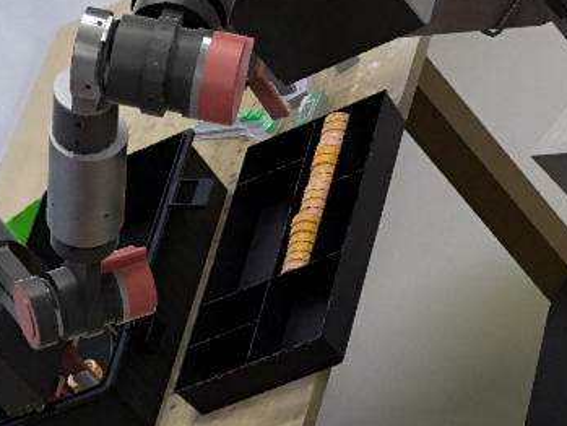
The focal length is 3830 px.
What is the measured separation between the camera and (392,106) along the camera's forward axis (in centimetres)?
376.5

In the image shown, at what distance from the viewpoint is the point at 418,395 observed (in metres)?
4.668

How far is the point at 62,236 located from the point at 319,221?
1.556 feet

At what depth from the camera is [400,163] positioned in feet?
16.693

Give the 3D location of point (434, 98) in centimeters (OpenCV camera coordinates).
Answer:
(15.7, -11.9, 396.8)

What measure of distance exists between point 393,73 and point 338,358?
1.412 feet

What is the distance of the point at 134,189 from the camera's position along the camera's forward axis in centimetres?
393.4

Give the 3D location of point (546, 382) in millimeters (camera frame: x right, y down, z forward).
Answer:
(271, 175, 3944)

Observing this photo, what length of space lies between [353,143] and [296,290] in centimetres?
19.1

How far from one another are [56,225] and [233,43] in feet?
0.879

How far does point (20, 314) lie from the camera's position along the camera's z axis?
3361 millimetres

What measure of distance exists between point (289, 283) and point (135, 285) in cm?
32.4

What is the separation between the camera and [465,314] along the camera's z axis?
4.731 metres

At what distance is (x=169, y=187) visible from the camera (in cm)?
380.7

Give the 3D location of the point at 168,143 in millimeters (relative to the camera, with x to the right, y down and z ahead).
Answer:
(-117, -70, 3881)

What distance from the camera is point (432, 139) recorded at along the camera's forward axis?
13.111 ft

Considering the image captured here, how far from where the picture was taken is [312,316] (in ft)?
11.900

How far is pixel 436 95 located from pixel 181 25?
0.887m
